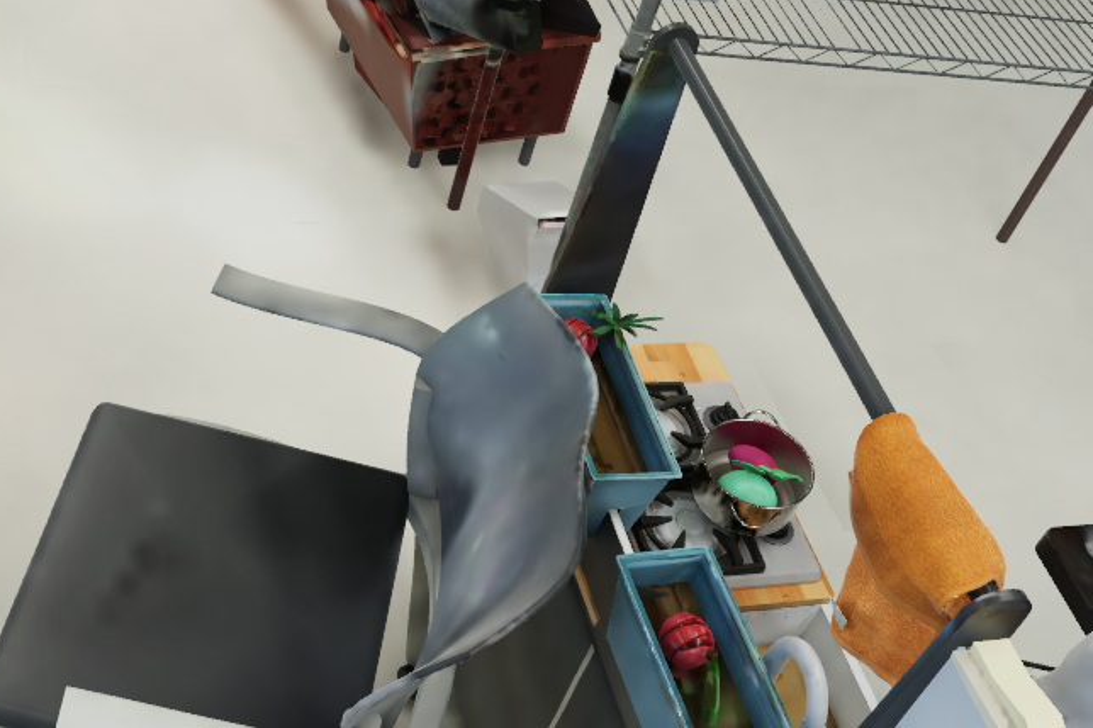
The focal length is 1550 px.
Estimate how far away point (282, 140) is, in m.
2.997
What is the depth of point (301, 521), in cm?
180.5
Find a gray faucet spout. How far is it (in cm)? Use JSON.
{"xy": [818, 720], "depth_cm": 137.4}
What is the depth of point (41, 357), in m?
2.491
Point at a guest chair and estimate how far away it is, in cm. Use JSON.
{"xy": [129, 627], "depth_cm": 166.2}
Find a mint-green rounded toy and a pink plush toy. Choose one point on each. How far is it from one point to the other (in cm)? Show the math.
Mint-green rounded toy: at (764, 491), depth ~ 168.7 cm
Pink plush toy: at (756, 465), depth ~ 171.9 cm
Gap across the image ~ 2.6 cm
Depth gap = 171.9 - 168.7 = 3.2 cm
Straight-line distance = sqrt(gap across the image**2 + depth gap**2) = sqrt(2.6**2 + 3.2**2) = 4.1 cm
